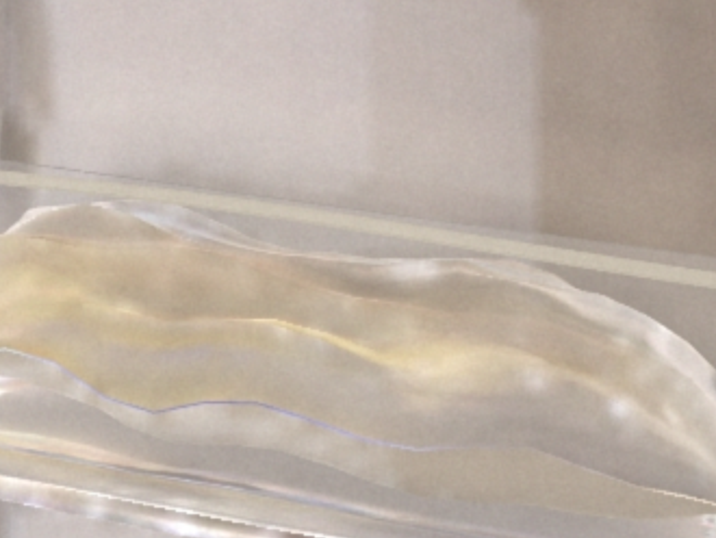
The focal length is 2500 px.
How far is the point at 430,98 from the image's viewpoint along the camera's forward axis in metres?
0.626

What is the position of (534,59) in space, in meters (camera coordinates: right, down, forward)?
(0.043, -0.051, 0.614)

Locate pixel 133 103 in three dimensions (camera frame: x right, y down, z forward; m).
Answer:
(-0.059, -0.043, 0.658)

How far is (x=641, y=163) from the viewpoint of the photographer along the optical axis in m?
0.607

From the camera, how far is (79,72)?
26.10 inches

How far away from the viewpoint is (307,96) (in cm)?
63.9

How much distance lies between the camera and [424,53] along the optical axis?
0.625 meters

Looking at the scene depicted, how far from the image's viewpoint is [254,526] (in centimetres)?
52.4

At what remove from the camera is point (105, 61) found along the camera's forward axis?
25.97 inches

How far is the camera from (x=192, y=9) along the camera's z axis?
648 millimetres

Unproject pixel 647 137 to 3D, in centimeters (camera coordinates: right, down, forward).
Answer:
(7.0, -3.2, 60.6)

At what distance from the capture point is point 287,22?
2.094 ft
